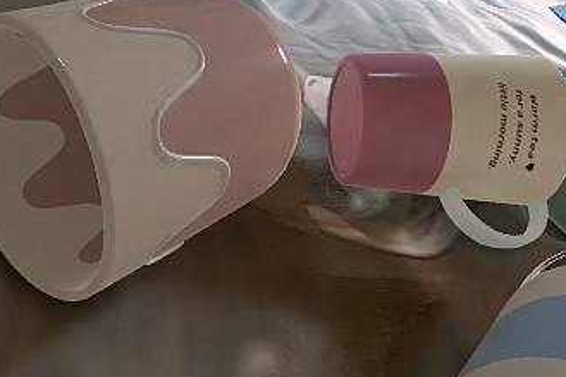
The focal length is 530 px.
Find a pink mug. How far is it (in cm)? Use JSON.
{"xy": [66, 112], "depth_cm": 19.3}
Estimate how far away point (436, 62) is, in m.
0.23
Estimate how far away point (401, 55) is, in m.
0.23
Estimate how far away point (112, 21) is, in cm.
13.0
